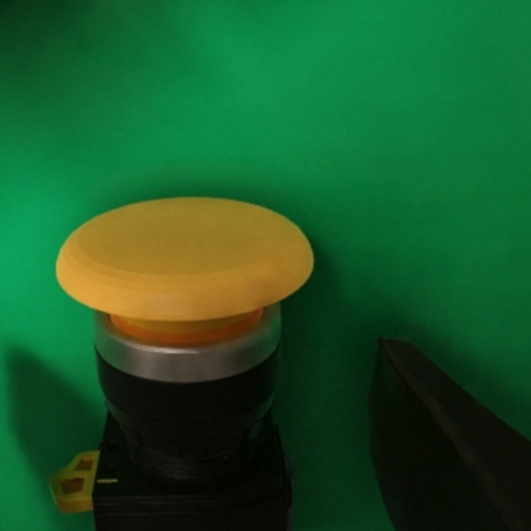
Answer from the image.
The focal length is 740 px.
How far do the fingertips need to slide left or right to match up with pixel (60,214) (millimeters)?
Left by 19mm
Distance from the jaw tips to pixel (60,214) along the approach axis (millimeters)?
16mm
